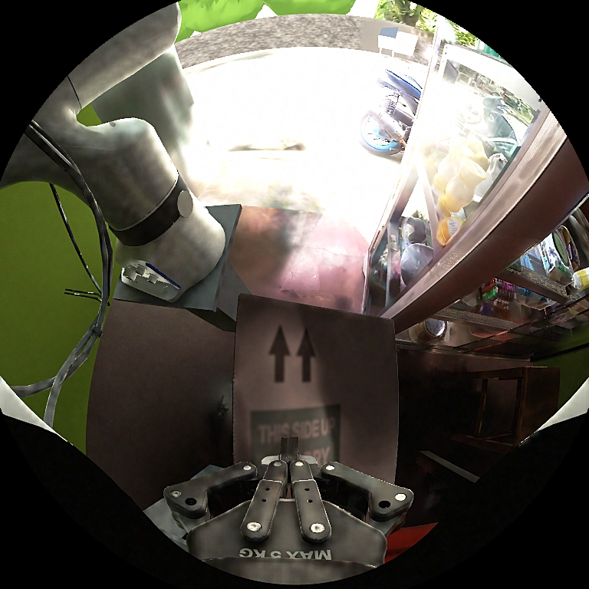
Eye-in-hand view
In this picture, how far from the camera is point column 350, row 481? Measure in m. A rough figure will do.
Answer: 0.08 meters.
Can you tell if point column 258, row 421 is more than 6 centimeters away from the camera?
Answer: Yep.
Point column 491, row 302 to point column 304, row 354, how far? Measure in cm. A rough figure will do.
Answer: 53 centimeters.
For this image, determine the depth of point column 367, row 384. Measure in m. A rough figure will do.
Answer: 0.21 meters.
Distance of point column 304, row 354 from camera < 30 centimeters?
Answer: Yep.
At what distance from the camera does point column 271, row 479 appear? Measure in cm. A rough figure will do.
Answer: 9 centimeters.
